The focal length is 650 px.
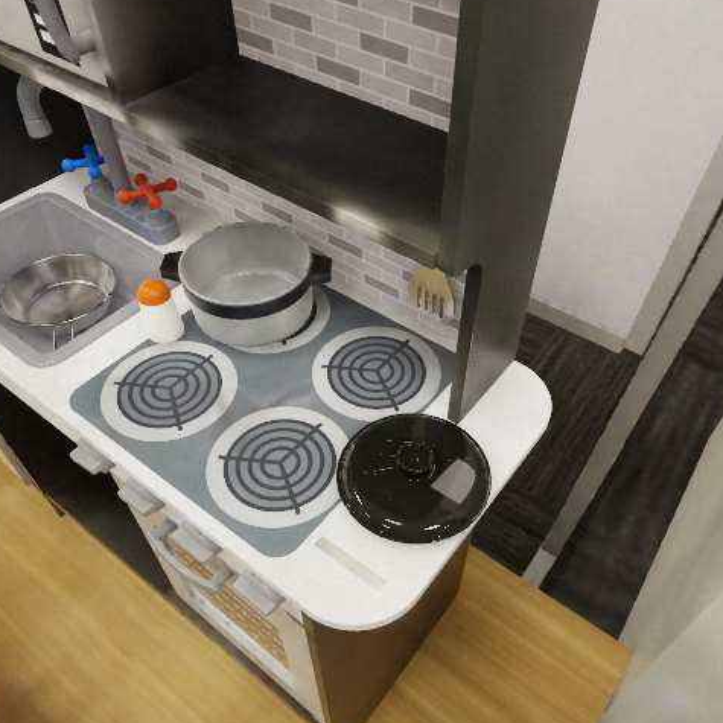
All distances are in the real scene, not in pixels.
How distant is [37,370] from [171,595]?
452 millimetres

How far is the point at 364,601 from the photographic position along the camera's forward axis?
0.449m

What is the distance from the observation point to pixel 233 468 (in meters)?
0.529

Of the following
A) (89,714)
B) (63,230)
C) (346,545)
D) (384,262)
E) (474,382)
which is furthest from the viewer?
(89,714)

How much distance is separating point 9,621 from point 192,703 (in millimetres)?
314

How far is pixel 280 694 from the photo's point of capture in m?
0.826

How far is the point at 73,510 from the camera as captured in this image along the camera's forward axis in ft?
3.352

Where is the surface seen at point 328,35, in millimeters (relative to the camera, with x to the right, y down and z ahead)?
(-25, -249, 515)

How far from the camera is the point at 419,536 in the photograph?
0.473 m

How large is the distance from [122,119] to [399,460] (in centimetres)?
34.1

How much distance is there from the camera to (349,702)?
725mm

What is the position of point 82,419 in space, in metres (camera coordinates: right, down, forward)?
(-0.236, 0.050, 0.567)

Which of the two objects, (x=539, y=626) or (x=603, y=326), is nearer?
(x=603, y=326)

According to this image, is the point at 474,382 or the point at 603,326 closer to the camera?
the point at 474,382

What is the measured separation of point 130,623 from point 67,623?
92mm

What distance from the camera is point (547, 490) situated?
1.416 metres

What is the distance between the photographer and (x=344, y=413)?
56.6 centimetres
